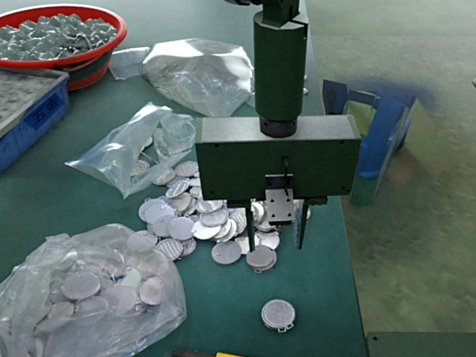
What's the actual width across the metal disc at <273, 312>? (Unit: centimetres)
4.2 centimetres
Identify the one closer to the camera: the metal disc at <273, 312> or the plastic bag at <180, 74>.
The metal disc
